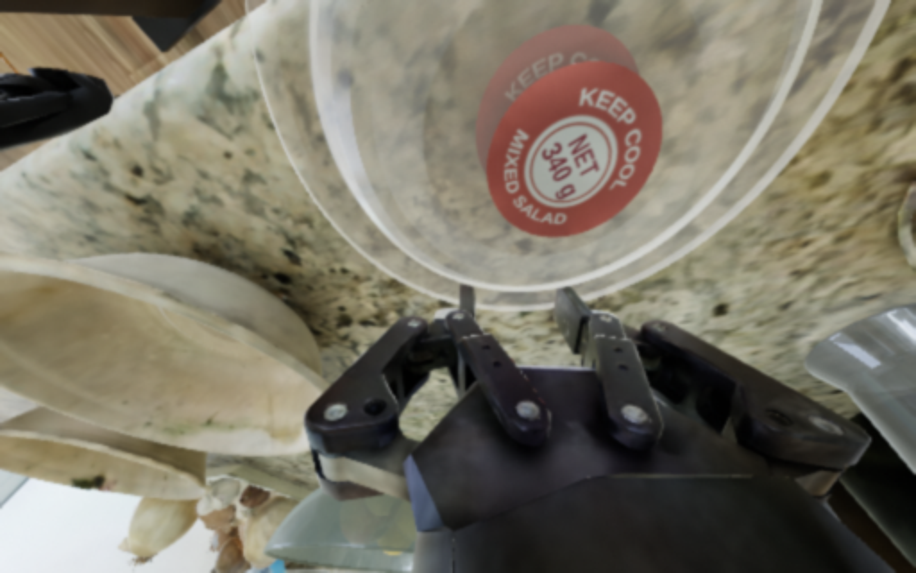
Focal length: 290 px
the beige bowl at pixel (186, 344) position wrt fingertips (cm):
25.6 to the left, 6.3 down, 3.9 forward
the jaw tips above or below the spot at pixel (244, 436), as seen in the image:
above
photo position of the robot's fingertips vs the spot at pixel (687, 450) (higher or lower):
higher
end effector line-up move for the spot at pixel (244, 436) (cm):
21.2 to the left, 13.6 down
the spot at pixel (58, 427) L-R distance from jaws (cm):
38.0 to the left
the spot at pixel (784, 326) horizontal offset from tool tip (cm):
18.8 to the right
